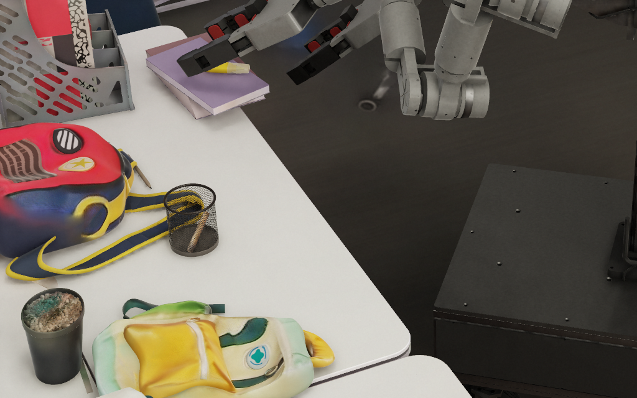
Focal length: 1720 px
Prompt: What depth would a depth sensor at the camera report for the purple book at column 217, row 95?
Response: About 3.30 m

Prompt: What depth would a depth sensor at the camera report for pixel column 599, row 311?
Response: About 3.30 m

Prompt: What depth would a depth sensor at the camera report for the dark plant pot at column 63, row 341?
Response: About 2.68 m

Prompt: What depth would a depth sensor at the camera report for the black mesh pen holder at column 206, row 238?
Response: About 3.02 m

